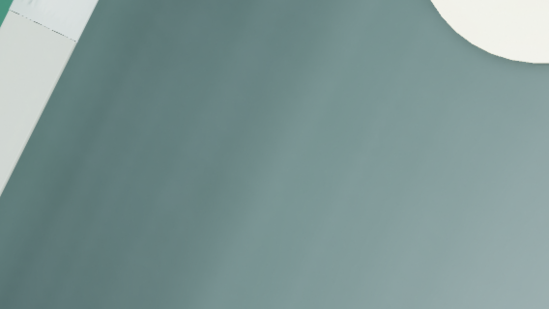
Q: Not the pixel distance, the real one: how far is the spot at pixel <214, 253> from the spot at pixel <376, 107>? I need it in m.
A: 0.10 m
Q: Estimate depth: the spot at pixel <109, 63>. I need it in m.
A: 1.39 m
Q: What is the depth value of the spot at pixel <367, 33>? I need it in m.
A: 1.36 m
